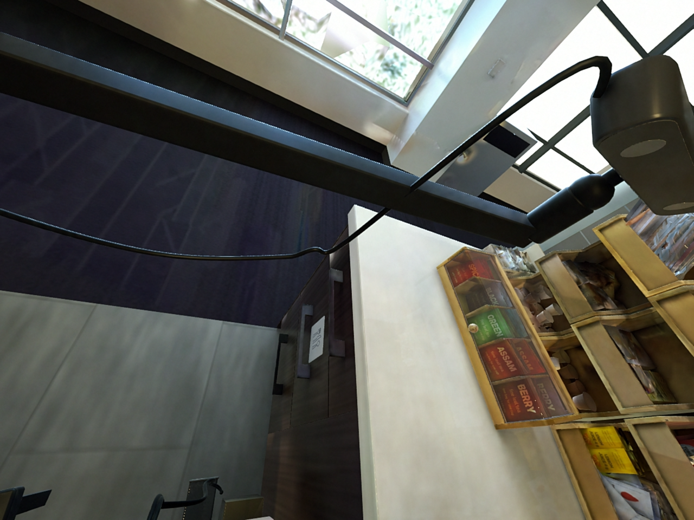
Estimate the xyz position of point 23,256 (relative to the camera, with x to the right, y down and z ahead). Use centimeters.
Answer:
(-124.3, -1.4, 99.7)

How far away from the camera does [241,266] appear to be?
138.1 centimetres

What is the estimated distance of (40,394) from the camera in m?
0.828

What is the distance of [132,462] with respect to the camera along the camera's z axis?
0.836 meters

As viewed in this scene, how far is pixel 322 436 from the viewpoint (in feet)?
1.815

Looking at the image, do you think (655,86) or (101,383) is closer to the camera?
(655,86)

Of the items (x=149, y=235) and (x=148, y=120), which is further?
(x=149, y=235)

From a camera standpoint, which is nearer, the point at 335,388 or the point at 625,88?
the point at 625,88

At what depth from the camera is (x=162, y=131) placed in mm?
154

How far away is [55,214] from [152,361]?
0.788 metres

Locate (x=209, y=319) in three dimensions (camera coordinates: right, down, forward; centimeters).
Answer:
(-62.0, 26.9, 116.8)

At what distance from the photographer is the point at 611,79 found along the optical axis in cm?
13.0

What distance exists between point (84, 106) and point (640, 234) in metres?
0.792

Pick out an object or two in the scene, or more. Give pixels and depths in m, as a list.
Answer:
- wooden box [477,305]: 0.557 m
- drawer [310,330]: 0.794 m

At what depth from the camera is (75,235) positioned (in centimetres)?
19.8

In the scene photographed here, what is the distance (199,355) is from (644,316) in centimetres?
135.5

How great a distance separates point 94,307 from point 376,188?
51.88 inches

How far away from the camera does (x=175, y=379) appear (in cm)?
100.0
